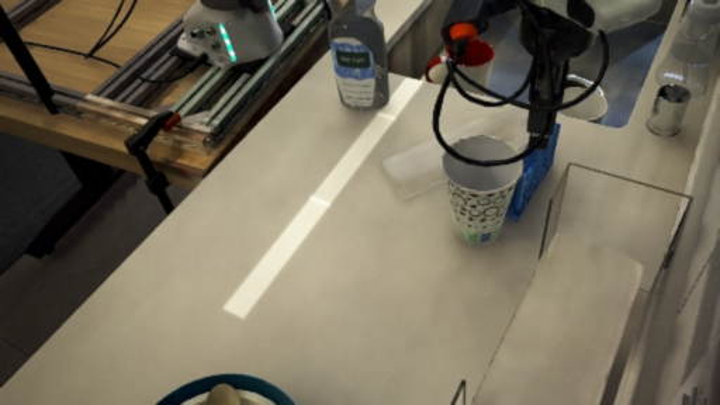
Determine the distance from the translucent soap pump bottle at pixel (684,71) to the dish soap bottle at pixel (366,71).
Approximately 44.2 centimeters
What's the distance to point (508,34) from the camera position?
Approximately 129.1 centimeters
The blue bowl at pixel (239,380) or the translucent soap pump bottle at pixel (684,71), which one's closer?
The blue bowl
From the camera, how far is point (238,13)?
Approximately 109.0 centimeters
Give me the range from the camera to the dish soap bottle at pixel (366,71).
Approximately 84.3 centimeters
How far is it from point (544,159) over to the blue bowl at pixel (239,380)?
Approximately 44.6 centimeters
What's the range from the camera to point (578,58)?
Approximately 121.3 centimeters
